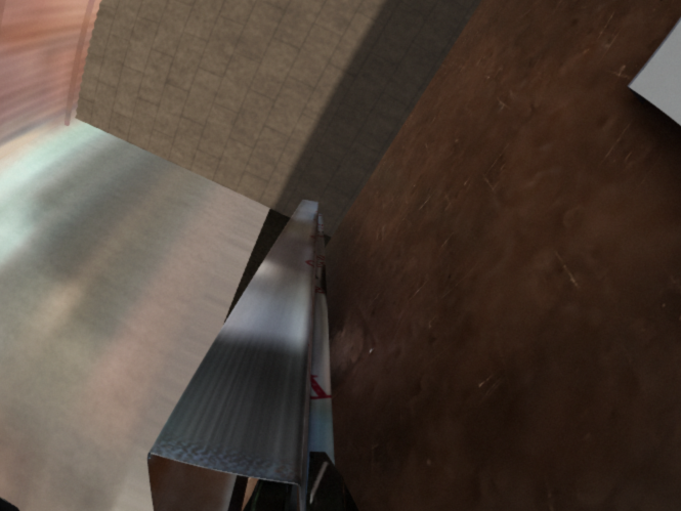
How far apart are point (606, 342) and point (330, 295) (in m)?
0.528

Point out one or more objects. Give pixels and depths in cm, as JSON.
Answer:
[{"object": "silver metal panel", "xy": [265, 430], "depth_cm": 9.3}]

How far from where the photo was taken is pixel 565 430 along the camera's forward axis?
147mm

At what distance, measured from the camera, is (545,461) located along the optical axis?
0.148 meters

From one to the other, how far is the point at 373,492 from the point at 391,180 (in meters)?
0.478

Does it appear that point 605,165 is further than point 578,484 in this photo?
Yes

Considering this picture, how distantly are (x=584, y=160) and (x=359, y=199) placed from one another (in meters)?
0.562

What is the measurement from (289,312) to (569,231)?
0.184 metres

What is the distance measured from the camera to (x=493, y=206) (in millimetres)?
299

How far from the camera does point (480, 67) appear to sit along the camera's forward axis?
42.7cm

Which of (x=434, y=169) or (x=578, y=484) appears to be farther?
(x=434, y=169)

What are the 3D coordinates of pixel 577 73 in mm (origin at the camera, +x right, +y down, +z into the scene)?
(207, -153, 233)

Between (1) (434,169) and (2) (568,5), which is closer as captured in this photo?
(2) (568,5)

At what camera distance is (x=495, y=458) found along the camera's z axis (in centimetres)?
18.0

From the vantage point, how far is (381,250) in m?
0.512

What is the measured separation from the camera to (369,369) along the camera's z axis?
0.387 meters

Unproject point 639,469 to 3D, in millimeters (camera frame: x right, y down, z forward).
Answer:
(132, 94, 98)

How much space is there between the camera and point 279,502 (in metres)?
0.066
